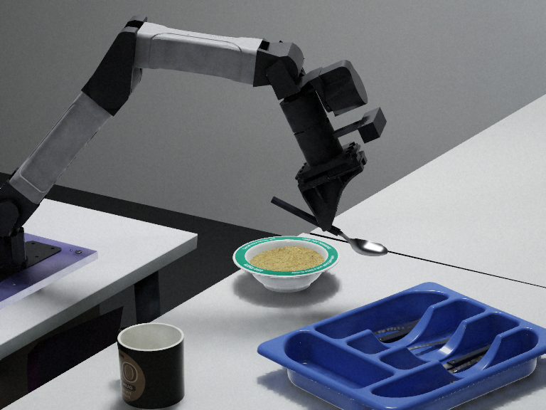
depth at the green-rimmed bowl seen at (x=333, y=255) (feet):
10.0
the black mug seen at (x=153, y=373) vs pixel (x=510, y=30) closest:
black mug seen at (x=153, y=373)
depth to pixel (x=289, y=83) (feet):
9.3
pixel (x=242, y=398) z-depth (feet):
8.8
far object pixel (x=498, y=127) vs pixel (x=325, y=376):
pixel (x=498, y=127)
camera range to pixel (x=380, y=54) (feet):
16.0
